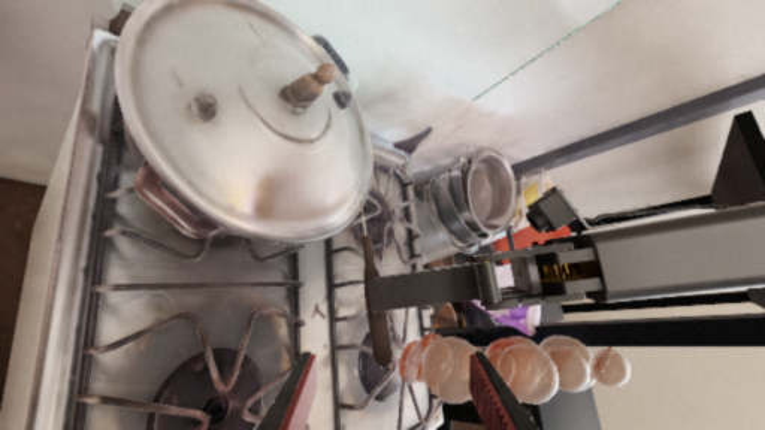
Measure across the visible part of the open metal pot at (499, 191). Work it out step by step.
Real size ≈ 23.0 cm
Edges: (480, 153), (501, 232)
Apparent size = √((501 − 480)² + (232 − 153)²) = 82 px
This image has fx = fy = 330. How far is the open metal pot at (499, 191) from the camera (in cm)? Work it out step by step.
Distance = focal length × real size / apparent size = 330 × 23.0 / 82 = 92.6 cm
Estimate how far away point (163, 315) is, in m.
0.326
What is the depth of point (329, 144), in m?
0.324
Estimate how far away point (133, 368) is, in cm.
29.9
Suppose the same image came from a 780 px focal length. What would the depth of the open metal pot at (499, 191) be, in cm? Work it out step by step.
Distance = focal length × real size / apparent size = 780 × 23.0 / 82 = 218.8 cm
